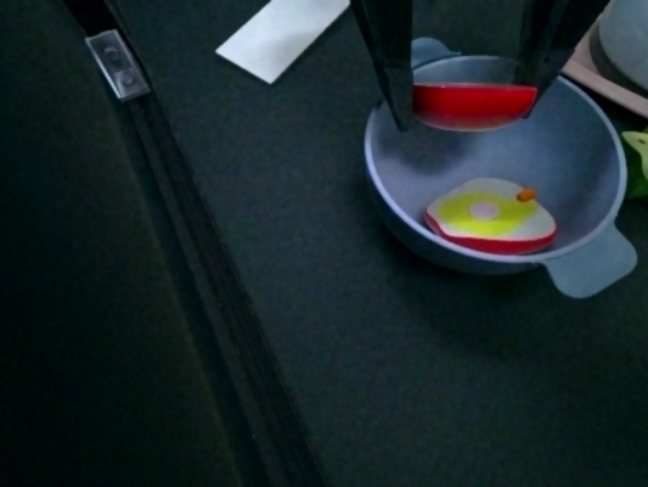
For my depth test, please say which of the white toy cleaver at 275,49 and point 73,39 is the farther object. The white toy cleaver at 275,49
Is point 413,113 located more distant from the camera compared to point 221,157? Answer yes or no. No
What is the range offset of point 593,442 behind point 16,180, in cm? About 7.2 centimeters
depth check: point 401,388 vs point 119,38, which is farther Point 119,38
Please compute the straight-line distance between the white toy cleaver at 275,49 and point 119,38. (Unit: cm) About 10.3 centimeters
